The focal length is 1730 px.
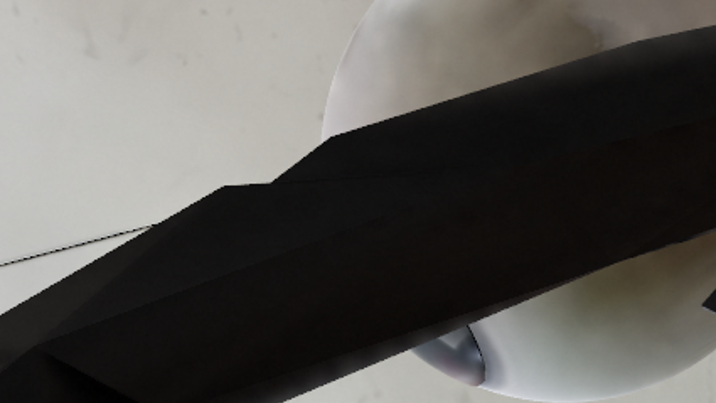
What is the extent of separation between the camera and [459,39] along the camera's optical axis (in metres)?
0.251

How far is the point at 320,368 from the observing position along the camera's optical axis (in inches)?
1.78

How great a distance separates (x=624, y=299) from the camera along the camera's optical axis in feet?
0.821

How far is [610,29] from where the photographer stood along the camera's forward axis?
246 millimetres

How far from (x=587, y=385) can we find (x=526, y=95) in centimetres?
22.2

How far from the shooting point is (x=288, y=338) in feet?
0.143

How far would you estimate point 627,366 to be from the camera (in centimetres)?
26.2

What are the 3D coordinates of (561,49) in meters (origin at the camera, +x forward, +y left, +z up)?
(0.246, -0.029, 0.022)

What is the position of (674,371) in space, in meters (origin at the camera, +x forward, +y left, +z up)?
(0.272, -0.050, -0.027)

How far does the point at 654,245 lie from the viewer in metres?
0.050

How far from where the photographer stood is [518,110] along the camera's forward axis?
4.8cm

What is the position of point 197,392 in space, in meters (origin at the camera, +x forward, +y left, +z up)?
(0.043, 0.004, -0.005)

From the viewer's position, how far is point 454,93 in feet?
0.818
